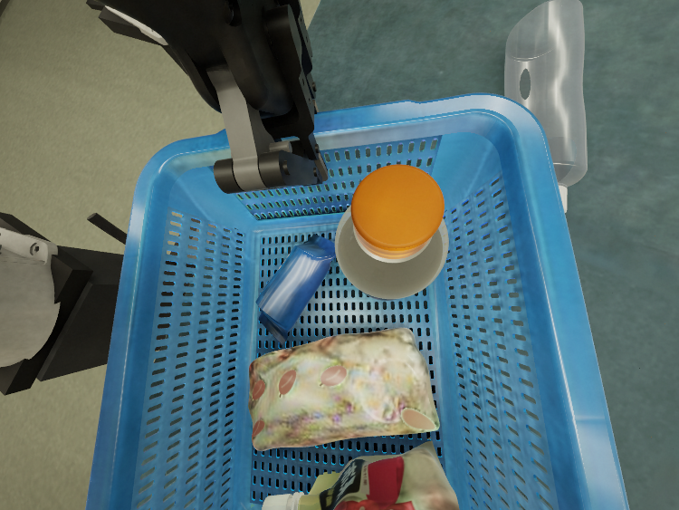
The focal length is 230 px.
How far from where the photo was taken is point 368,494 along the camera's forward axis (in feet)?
0.477

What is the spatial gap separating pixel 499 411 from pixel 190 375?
0.219 metres

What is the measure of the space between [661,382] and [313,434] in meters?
0.274

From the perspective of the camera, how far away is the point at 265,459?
0.211 meters

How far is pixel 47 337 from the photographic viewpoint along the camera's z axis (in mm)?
277

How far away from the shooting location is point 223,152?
163 mm

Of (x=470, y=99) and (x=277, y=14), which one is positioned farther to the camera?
(x=470, y=99)

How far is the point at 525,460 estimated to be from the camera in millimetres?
125

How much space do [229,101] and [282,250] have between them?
190 mm

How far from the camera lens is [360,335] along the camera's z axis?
19.7 centimetres

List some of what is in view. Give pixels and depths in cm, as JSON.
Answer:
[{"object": "blue snack packet", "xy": [294, 296], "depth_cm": 20.1}, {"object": "blue basket", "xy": [574, 410], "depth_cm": 10.2}]

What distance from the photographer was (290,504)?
0.166 m

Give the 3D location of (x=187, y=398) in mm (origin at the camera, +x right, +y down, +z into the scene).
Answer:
(-117, 110, 175)

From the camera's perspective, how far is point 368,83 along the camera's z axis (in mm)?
268

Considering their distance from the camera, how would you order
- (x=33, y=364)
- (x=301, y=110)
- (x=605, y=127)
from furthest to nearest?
(x=33, y=364) → (x=605, y=127) → (x=301, y=110)

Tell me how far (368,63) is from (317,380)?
0.339 metres

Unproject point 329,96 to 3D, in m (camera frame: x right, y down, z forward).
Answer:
(-0.012, -0.188, 0.274)
